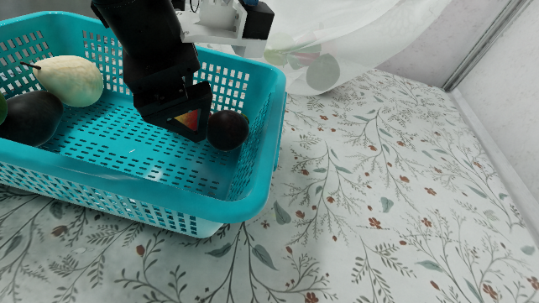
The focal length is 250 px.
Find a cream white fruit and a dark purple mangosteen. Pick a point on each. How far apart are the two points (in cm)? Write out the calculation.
Cream white fruit: pixel (64, 81), depth ≈ 31.6 cm
Dark purple mangosteen: pixel (228, 133), depth ≈ 32.3 cm
Offset in the image plane ≈ 21.9 cm
Depth offset = 32.3 - 31.6 = 0.7 cm
Straight-line distance = √(offset in the image plane² + depth offset²) = √(21.9² + 0.7²) = 21.9 cm
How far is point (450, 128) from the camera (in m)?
0.556
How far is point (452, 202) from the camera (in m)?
0.376
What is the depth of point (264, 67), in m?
0.344
